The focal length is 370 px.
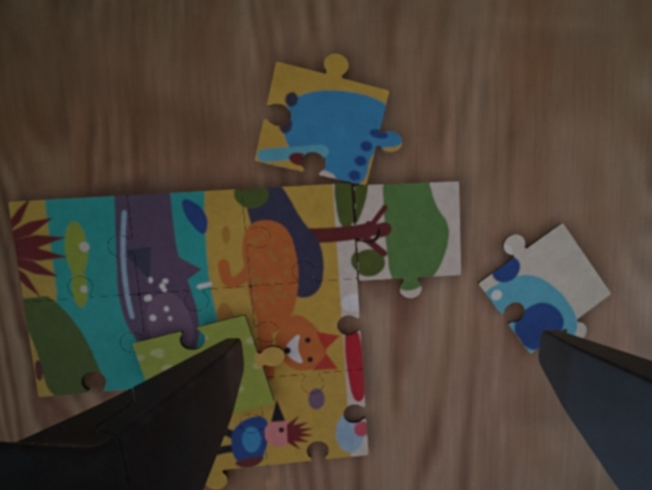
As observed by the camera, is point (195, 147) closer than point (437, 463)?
Yes

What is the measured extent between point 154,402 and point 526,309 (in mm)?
202

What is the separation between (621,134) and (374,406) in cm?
20.9

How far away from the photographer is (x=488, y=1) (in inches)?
7.70

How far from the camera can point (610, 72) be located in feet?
0.66

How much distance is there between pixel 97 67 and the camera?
7.55 inches

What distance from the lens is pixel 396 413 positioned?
0.22 metres

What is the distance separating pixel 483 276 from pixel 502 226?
3.0 cm

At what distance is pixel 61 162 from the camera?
196 millimetres

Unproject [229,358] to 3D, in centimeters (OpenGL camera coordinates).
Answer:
(-2.5, -2.9, -9.8)

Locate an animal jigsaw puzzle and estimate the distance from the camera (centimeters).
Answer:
(189, 234), 19.8 centimeters

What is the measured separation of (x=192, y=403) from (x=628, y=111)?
10.14 inches

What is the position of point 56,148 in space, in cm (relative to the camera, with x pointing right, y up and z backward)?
(-13.6, 4.9, -19.5)

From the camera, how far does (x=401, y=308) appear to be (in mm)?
210

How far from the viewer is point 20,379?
0.674 feet

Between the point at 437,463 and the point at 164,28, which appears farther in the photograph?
the point at 437,463

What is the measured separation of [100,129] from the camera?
0.20 m
